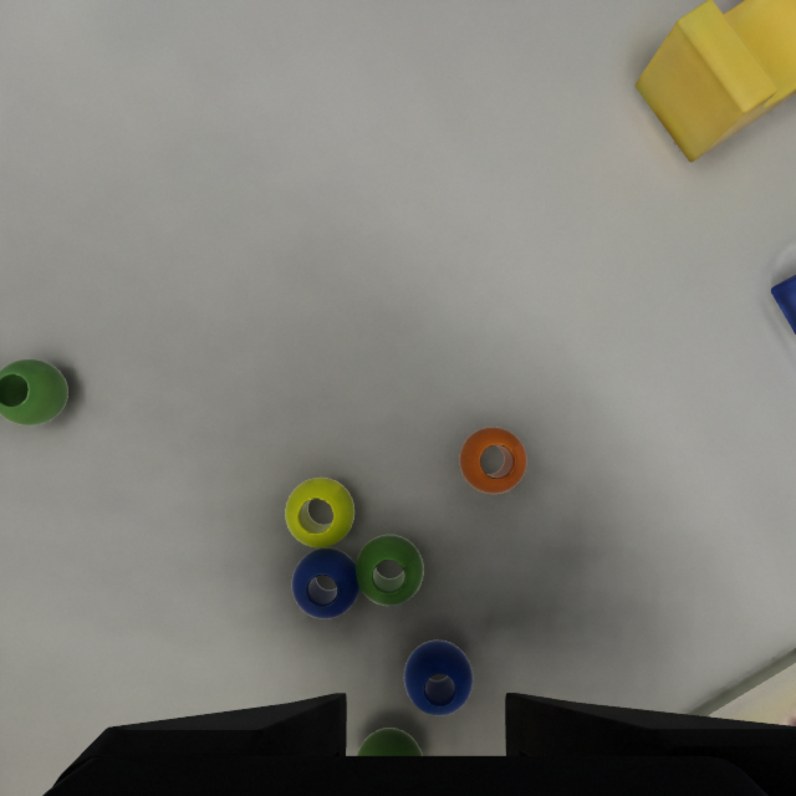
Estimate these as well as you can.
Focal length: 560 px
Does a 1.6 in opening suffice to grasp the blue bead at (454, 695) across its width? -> yes
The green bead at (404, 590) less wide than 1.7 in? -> yes
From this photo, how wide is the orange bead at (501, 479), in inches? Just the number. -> 0.7
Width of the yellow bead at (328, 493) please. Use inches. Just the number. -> 0.7
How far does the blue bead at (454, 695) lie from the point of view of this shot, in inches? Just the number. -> 5.8
